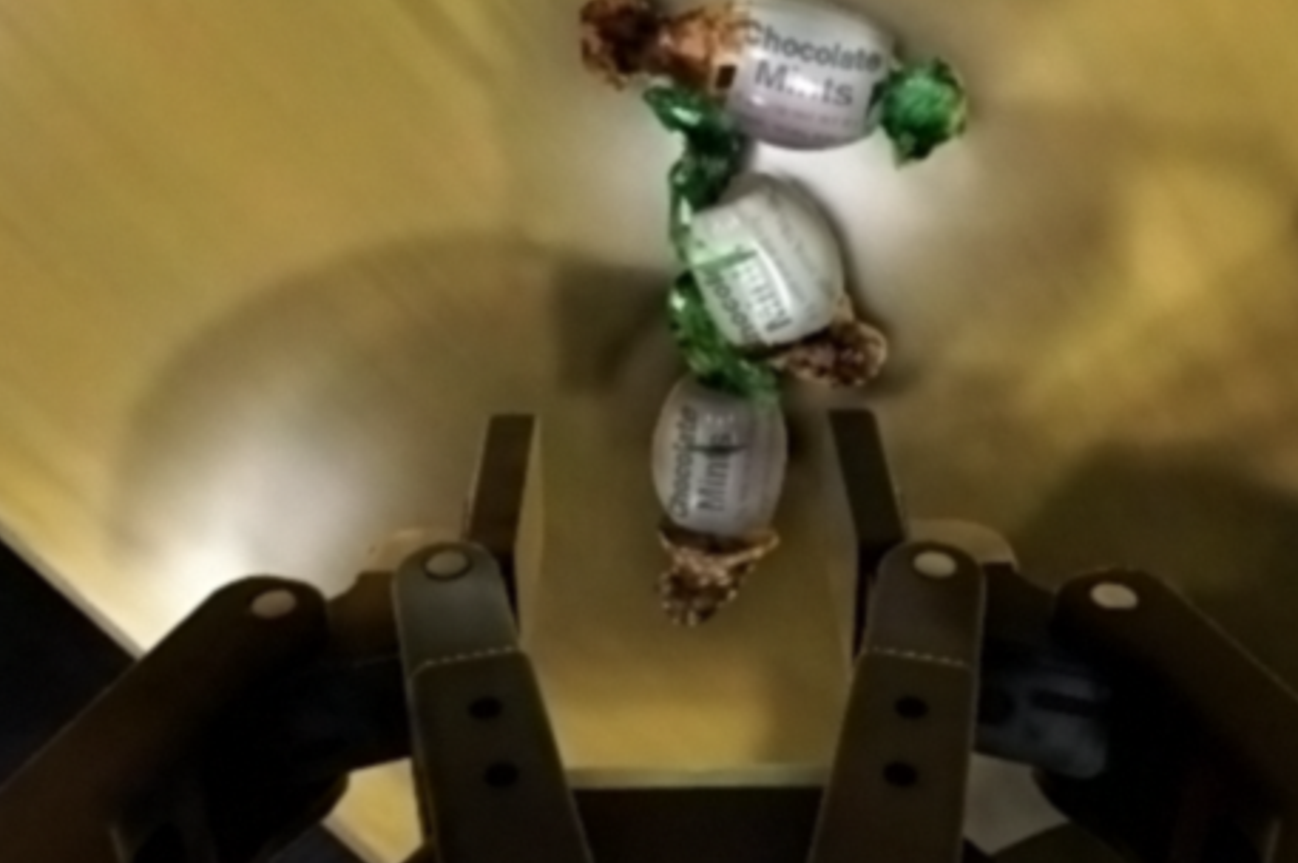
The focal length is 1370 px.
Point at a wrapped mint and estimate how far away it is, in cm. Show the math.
Position in the image: (711, 461)
Edges: (653, 447), (786, 447)
Span in the image = 786 − 653 = 133 px
Real span ≈ 2.0 cm
Depth = focal length × real span / span in the image = 1370 × 2.0 / 133 = 20.6 cm
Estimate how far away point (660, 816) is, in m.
0.12
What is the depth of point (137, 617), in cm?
23.5
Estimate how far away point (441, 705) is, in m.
0.13
